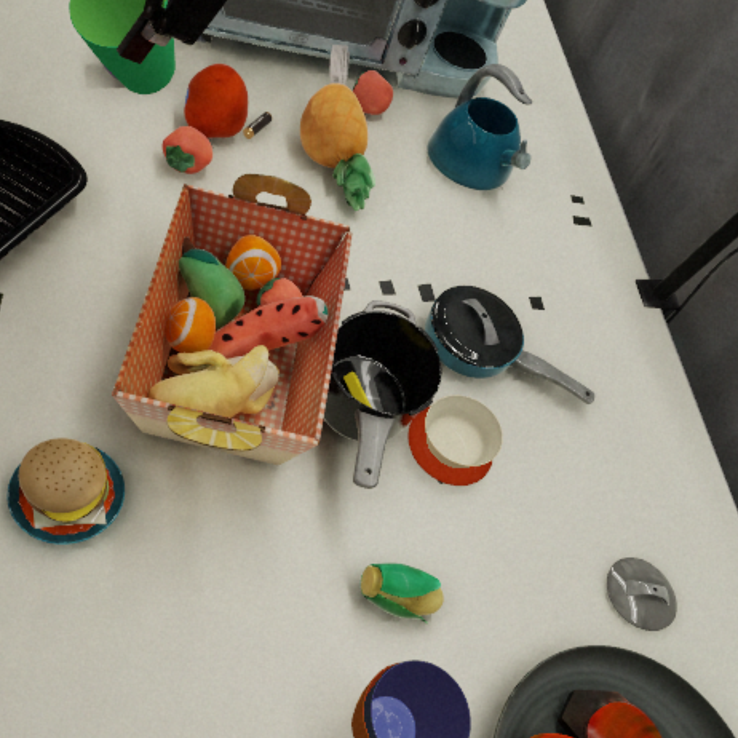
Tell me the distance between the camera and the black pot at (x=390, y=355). Approximately 756 mm
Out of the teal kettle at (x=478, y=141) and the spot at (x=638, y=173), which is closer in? The teal kettle at (x=478, y=141)
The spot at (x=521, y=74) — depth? Approximately 1194 mm
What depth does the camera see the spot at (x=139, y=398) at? Approximately 560 mm
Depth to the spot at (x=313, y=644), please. Approximately 586 mm
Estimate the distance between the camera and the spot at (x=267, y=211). Approximately 727 mm
